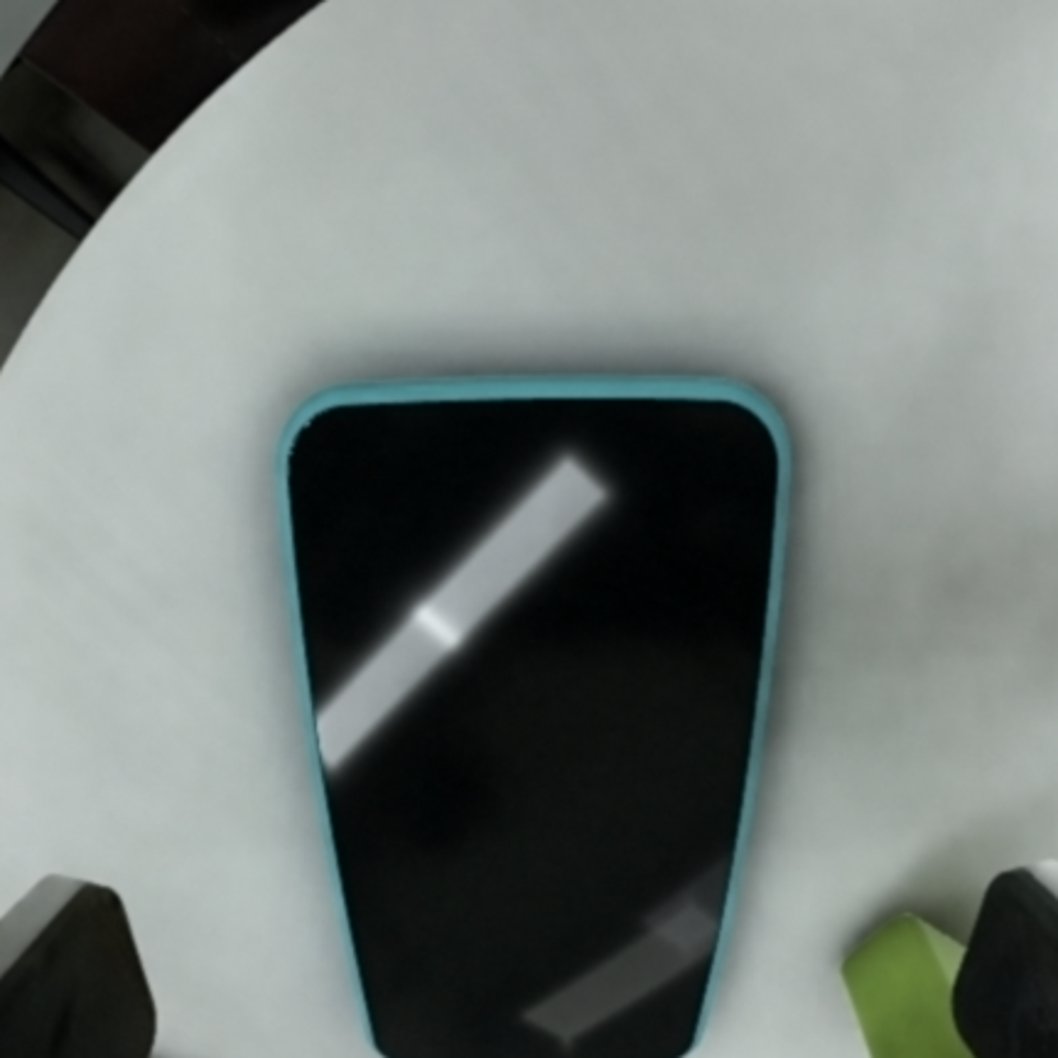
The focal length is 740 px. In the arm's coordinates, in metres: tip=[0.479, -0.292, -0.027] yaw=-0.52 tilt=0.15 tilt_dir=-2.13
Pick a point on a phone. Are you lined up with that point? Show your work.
Phone: pixel (519, 799)
Where the gripper would land: (551, 742)
Error right in the picture ≈ -0.005 m
Error up in the picture ≈ -0.010 m
Picture right, in the arm's axes = (cos(yaw), sin(yaw)) = (cos(-0.52), sin(-0.52)) = (0.868, -0.497)
Picture up, in the arm's axes = (-sin(yaw), cos(yaw)) = (0.497, 0.868)
Move = error right * picture right + error up * picture up = -0.005 * (0.868, -0.497) + (-0.010) * (0.497, 0.868) = (-0.009, -0.006) m
Goal = tip + move = (0.479, -0.292) + (-0.009, -0.006) = (0.470, -0.298) m
Distance to move = sqrt((-0.009)^2 + (-0.006)^2) = 0.011 m
Lined up (within 0.02 m)? 0.011 < 0.02, so yes
